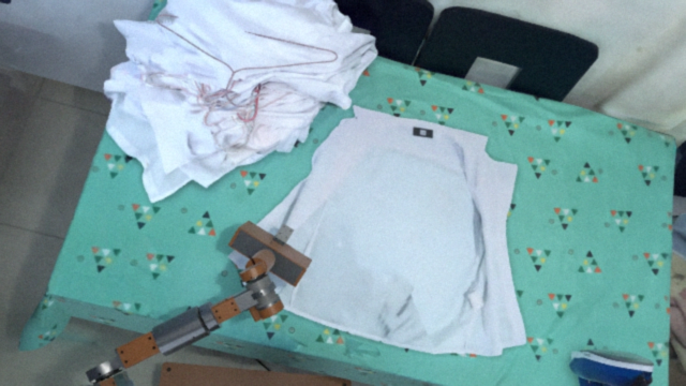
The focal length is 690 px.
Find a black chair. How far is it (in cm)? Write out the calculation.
Location: (541, 57)
Edges: (428, 34), (586, 71)
Size in pixels = sqrt((586 - 428)^2 + (71 - 34)^2) = 162 px
Actual size ≈ 41.1 cm
Distance = focal length * actual size / size in pixels = 690 * 41.1 / 162 = 175.1 cm
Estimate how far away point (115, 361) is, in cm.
120.1
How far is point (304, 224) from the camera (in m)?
1.615
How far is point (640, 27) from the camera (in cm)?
159.5
